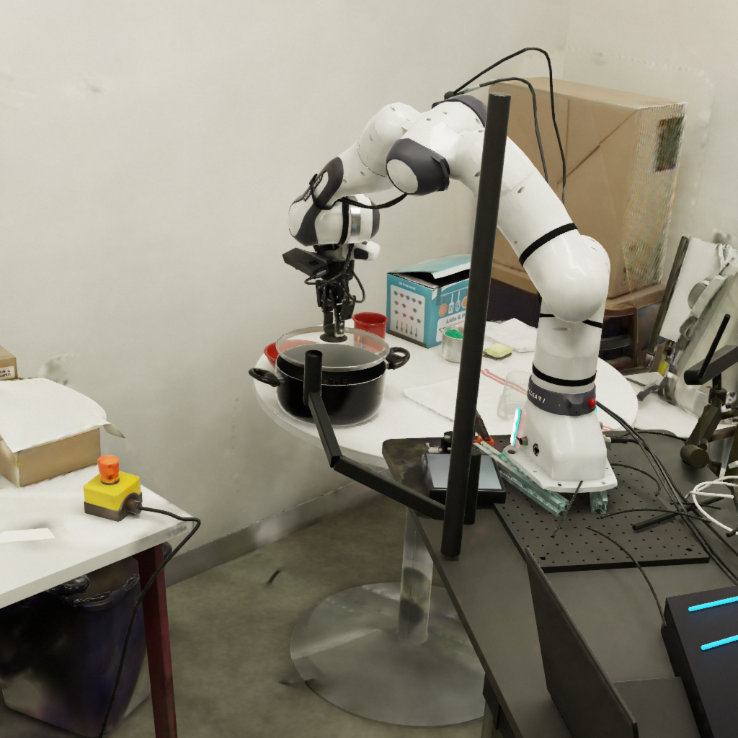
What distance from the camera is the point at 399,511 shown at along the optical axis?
380.5 centimetres

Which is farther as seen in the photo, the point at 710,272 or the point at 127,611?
the point at 710,272

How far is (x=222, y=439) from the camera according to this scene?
3.331 m

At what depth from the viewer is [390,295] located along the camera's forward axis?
3.099 metres

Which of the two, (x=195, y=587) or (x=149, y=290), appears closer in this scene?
(x=149, y=290)

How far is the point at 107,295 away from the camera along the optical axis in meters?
2.905

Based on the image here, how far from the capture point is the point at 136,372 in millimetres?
3042

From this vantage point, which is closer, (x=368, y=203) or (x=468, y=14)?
(x=368, y=203)

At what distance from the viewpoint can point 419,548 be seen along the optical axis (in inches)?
116.75

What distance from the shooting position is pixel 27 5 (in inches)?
99.64

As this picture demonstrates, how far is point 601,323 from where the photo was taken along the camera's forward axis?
210.1 cm

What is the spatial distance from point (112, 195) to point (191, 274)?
0.330 m

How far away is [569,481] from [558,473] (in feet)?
0.083

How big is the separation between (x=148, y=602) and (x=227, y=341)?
103.3 cm

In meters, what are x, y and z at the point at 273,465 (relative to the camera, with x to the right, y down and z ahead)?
(-0.278, 0.282, 3.513)

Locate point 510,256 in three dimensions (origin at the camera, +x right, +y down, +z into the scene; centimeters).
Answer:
(43.0, -34.3, 367.3)

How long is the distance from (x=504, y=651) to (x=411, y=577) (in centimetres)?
129.8

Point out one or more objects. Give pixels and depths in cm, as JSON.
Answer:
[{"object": "glass pot lid", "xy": [354, 349], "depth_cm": 257.6}, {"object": "stop button", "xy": [112, 491], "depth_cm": 215.9}, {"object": "black panel", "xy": [574, 667], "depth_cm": 141.1}]
